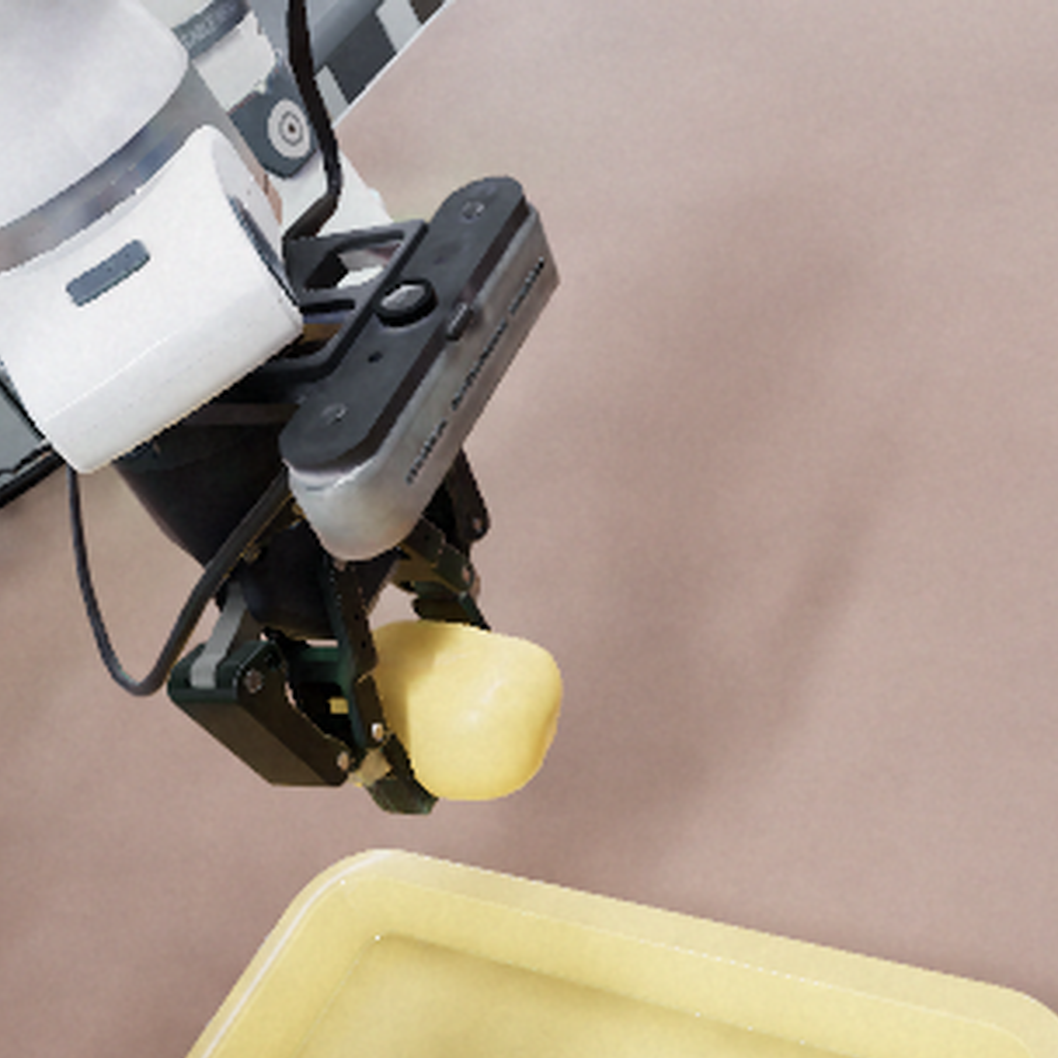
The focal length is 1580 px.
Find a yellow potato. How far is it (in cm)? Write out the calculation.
Pixel: (471, 739)
Edges: (468, 626), (468, 799)
Apparent size = 799 - 626 = 173 px
Actual size: about 5.8 cm
Depth = focal length * actual size / apparent size = 1580 * 5.8 / 173 = 53.0 cm
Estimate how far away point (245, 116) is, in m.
0.955
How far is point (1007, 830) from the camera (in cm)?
57.6
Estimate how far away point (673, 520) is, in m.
0.782
